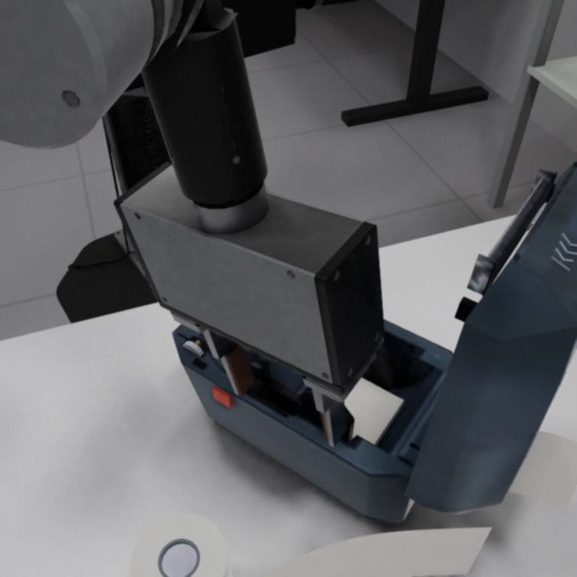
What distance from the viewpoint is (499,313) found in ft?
0.886

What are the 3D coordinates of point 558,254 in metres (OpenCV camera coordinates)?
(0.125, -0.016, 0.273)

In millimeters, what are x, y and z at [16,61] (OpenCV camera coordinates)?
(-65, -54, 140)

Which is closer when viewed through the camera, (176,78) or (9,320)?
(176,78)

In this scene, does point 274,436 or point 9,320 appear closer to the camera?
point 274,436

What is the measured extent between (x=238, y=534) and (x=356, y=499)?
0.331 feet

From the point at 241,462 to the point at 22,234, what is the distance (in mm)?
1630

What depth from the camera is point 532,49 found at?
1617 mm

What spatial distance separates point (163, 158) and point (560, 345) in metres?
1.054

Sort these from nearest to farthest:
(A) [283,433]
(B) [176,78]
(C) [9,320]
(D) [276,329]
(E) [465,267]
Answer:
(B) [176,78], (D) [276,329], (A) [283,433], (E) [465,267], (C) [9,320]

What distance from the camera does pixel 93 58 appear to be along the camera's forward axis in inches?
5.34

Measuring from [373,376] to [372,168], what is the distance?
172.6 centimetres

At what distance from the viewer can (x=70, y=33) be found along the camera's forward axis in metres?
0.132

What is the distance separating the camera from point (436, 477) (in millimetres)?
368

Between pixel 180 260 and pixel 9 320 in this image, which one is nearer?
pixel 180 260

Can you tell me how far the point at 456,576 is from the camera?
454 mm

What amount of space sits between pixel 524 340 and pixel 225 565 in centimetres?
24.0

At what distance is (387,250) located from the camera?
72.7 centimetres

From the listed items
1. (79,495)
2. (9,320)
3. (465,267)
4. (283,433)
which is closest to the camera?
(283,433)

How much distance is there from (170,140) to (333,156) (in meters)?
2.017

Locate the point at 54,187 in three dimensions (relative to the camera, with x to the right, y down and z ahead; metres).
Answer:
(-0.827, -0.357, 2.086)

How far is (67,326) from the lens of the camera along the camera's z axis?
0.642 meters

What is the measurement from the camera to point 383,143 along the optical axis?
89.53 inches
